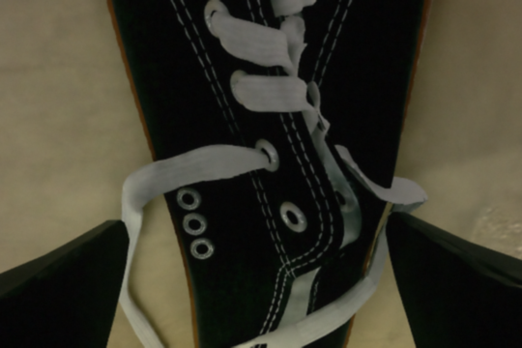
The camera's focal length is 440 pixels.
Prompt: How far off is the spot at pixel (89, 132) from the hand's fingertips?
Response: The spot at pixel (89, 132) is 2.6 inches away.

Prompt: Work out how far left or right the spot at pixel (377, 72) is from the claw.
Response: Best guess: 1.3 inches right.

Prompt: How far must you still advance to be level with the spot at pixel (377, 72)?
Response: The spot at pixel (377, 72): 0.5 inches.

